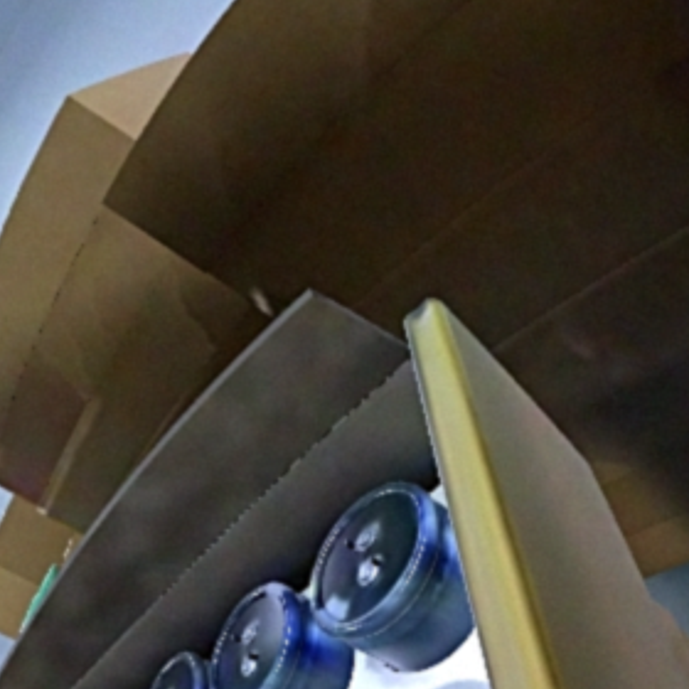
> Need depth of pixel 407,129 from the camera. (in centimetres) Round it. Format: JSON
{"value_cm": 29}
> Distance, pixel 107,353 to pixel 244,183? (in centimetres) Round it. Format: JSON
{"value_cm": 32}
> Which sits in front relative to the camera, pixel 244,183 or pixel 252,641? Format: JSON
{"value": "pixel 252,641"}
> Which has more distance from the camera: pixel 648,104 or pixel 107,353? Format: JSON
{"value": "pixel 107,353"}
> What's the distance from my viewpoint to pixel 225,525? (in centimetres) Round it. Format: JSON
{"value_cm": 16}
